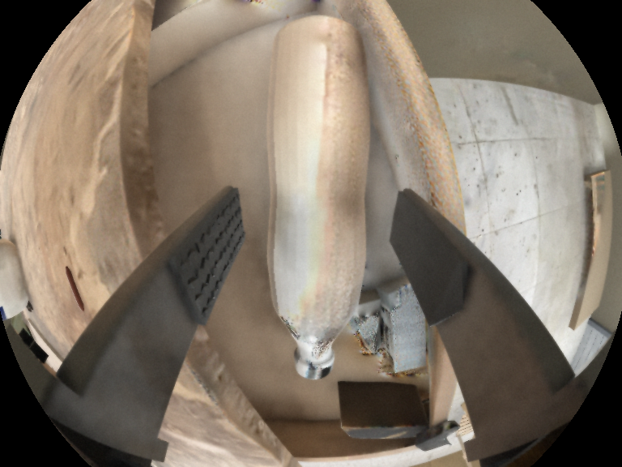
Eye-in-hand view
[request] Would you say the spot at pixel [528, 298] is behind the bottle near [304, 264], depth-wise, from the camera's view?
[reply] Yes
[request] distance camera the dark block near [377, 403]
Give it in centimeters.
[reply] The camera is separated from the dark block near [377, 403] by 15.1 centimeters.
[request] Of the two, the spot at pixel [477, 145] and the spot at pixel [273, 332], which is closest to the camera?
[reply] Weighing the spot at pixel [477, 145] against the spot at pixel [273, 332] for camera distance, the nearer is the spot at pixel [273, 332].
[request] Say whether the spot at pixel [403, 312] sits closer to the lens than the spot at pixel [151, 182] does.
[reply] No
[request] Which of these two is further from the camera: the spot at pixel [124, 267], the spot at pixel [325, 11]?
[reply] Of the spot at pixel [124, 267] and the spot at pixel [325, 11], the more remote from the camera is the spot at pixel [325, 11].
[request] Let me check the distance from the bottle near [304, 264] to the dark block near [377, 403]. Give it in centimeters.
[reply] The distance from the bottle near [304, 264] to the dark block near [377, 403] is 15.9 centimeters.
